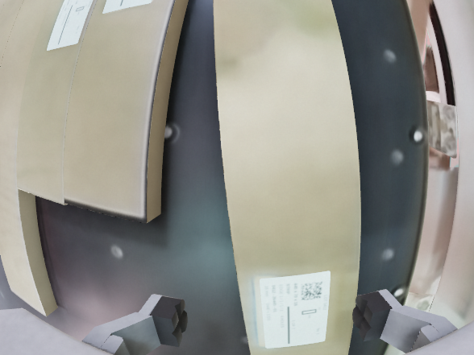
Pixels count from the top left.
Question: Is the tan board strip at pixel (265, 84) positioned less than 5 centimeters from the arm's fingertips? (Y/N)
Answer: N

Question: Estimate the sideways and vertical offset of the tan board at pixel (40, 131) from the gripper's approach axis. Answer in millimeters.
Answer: 163 millimeters to the left, 86 millimeters up

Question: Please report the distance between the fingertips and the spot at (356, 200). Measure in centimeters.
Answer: 7.1 centimeters

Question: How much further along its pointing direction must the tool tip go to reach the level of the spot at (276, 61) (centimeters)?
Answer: 2.9 centimeters

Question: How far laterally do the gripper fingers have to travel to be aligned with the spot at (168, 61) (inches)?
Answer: 2.4 inches to the left

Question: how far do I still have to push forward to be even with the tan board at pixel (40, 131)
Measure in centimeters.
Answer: 2.9 centimeters

